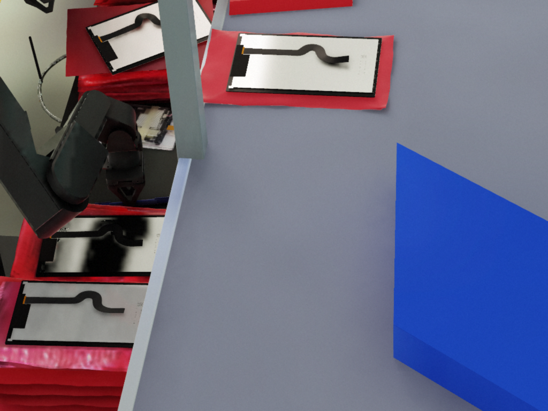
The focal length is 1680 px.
Length of the straight line joining the display panel at (117,43) and point (304,47)? Use a full sentence. -> Measured in 3D, the distance from the display panel at (117,43) to point (304,47) is 76 centimeters.
Is it the case that the flat red sleeve at (222,51) is closer to the camera than the display panel at (117,43)? (yes/no) -> Yes.
From the camera, how far is point (250,161)? Use a full sentence. -> Point (250,161) sits 246 centimeters from the camera.
Point (253,326) — depth? Use a full sentence. -> Point (253,326) has a depth from the camera of 222 centimeters.
